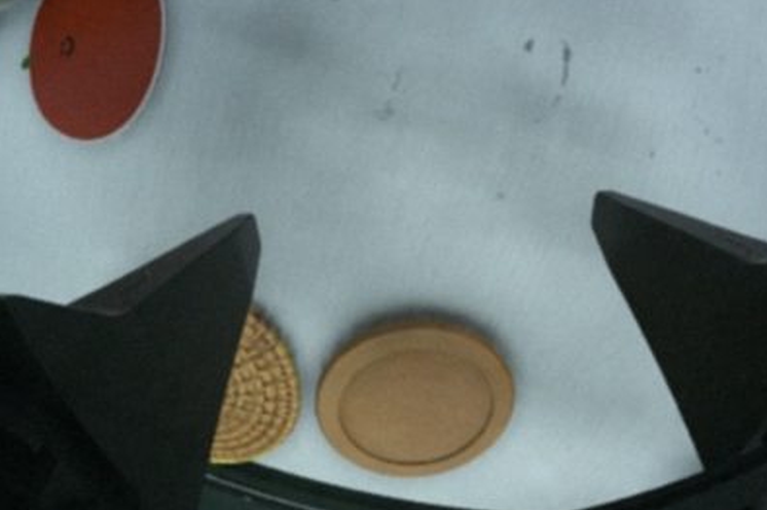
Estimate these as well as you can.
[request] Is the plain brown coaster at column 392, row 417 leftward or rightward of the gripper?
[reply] Left
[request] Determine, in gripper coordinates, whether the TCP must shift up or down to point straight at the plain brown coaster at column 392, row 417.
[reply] Down
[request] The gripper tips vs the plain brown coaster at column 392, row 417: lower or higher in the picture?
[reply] Higher
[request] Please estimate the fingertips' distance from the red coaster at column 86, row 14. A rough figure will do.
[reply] 17 centimetres
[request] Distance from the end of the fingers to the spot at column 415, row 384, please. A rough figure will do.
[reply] 10 centimetres
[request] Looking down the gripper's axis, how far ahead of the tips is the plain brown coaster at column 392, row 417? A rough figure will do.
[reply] 3 centimetres
